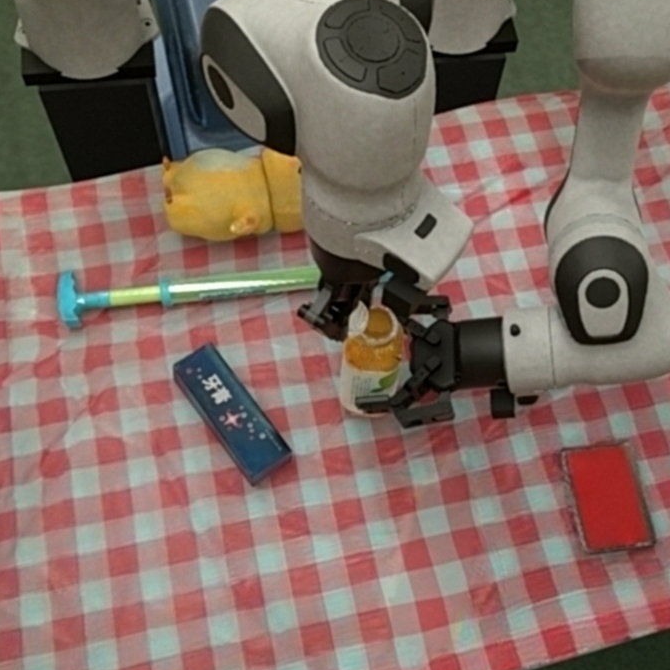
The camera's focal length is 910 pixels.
The green water gun @ 222,284 appears at a camera distance of 42.5 inches.
From the lens, the red flat case @ 600,515 is about 38.3 inches away.
From the lens, the dark blue box @ 246,417 is about 39.0 inches away.
The surface at 74,100 sits 49.8 inches from the camera.
